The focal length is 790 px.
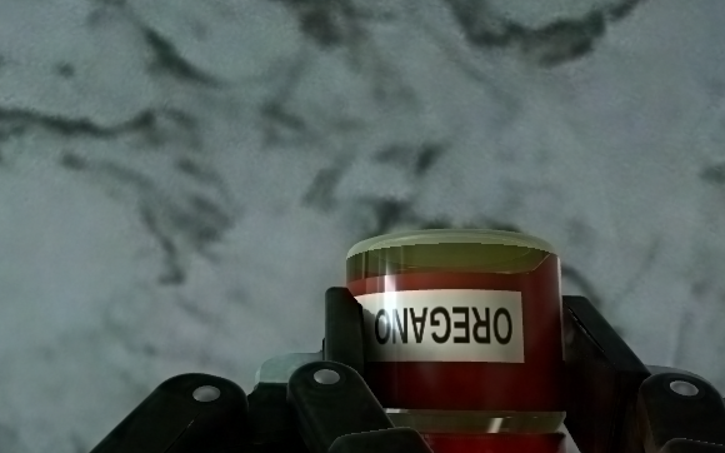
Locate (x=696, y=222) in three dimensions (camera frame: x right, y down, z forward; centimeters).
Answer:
(9.6, -0.1, 23.7)

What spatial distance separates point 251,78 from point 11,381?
0.365 feet

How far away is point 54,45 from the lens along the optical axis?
0.752 feet

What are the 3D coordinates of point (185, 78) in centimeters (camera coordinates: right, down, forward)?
(-5.3, -4.4, 23.1)

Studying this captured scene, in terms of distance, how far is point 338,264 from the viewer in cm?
22.8

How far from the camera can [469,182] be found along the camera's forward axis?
23.4 cm

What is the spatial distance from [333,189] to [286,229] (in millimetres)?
18

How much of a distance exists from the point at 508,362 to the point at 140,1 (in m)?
0.157

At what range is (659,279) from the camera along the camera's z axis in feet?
0.769

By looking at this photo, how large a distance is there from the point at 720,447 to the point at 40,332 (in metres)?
0.179

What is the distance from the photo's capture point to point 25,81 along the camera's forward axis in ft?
0.745

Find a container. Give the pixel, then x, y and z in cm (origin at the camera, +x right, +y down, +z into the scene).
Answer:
(451, 324), at (1.6, 1.8, 14.5)

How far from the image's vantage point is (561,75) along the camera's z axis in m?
0.239

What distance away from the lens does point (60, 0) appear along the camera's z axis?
0.231 m

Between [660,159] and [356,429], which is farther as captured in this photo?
[660,159]

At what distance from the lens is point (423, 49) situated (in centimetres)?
23.7
